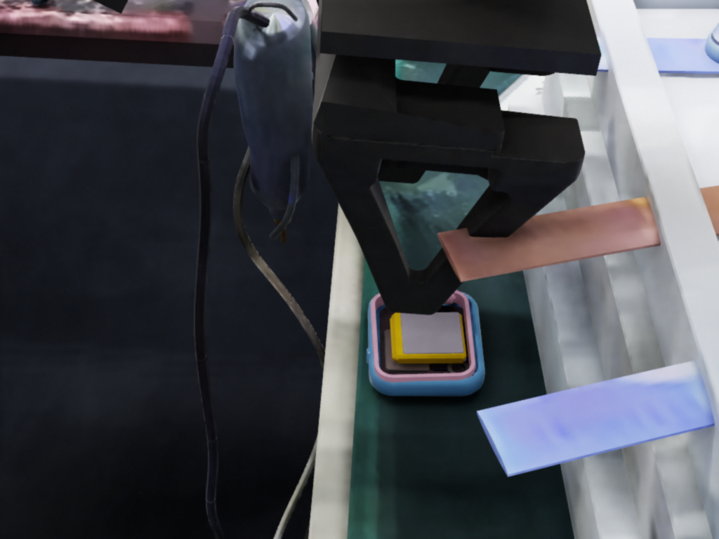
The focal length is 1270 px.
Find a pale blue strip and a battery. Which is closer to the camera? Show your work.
Pale blue strip: pixel (571, 421), depth ≈ 29.3 cm
Battery: pixel (415, 344), depth ≈ 43.3 cm
Depths: 29.3 < 43.3
Closer to the camera: pale blue strip
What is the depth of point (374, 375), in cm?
42.6
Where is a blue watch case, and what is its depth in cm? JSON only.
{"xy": [432, 387], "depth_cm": 42.4}
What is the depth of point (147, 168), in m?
1.752
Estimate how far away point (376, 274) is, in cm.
35.8
